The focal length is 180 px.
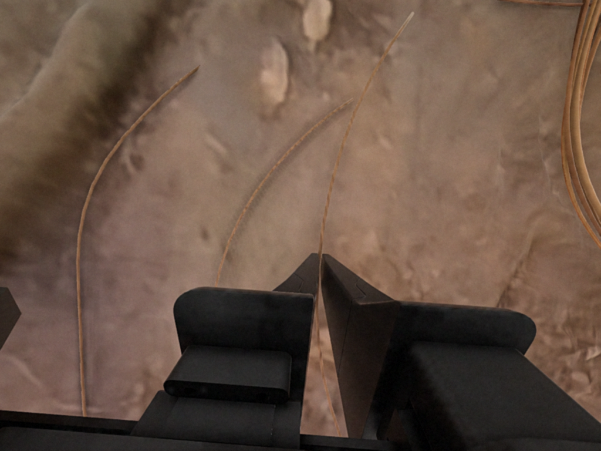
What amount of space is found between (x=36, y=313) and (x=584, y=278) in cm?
52.1

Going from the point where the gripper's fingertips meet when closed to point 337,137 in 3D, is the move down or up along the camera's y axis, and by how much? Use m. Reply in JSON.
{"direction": "up", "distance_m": 0.101}

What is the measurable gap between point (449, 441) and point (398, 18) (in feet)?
0.879

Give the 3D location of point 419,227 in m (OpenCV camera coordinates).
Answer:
(0.112, 0.002, 0.173)

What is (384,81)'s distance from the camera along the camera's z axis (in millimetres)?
166

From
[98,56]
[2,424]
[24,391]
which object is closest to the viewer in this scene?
[2,424]

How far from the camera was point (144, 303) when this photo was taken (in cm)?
19.2

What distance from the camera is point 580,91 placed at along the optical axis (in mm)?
143

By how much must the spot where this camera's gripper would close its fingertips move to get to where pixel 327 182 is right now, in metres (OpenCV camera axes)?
(0.014, -0.060, 0.051)

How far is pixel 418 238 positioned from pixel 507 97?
0.150m

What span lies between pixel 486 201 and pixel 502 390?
207 mm

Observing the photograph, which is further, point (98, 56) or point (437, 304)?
point (98, 56)

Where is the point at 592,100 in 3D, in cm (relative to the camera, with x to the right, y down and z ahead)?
(27.1, -11.6, 17.0)

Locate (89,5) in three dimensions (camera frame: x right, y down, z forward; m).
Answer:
(-0.168, -0.175, 0.146)

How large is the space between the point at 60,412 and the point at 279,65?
0.367m

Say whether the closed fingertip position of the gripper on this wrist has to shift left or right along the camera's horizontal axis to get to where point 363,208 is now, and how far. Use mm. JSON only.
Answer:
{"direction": "right", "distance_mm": 45}

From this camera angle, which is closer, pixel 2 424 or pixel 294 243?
pixel 2 424

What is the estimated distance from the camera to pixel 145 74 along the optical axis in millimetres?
165

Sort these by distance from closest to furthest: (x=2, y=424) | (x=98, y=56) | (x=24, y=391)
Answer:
(x=2, y=424) < (x=98, y=56) < (x=24, y=391)

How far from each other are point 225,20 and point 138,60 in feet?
0.278

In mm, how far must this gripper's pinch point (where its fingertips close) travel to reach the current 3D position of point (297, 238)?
50

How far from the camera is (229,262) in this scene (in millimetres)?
173

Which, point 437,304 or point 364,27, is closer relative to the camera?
point 437,304

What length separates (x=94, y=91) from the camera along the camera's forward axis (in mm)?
148

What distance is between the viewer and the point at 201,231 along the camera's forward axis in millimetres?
173

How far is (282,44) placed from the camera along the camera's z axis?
0.149 meters

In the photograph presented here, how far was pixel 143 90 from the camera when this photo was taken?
0.165 meters
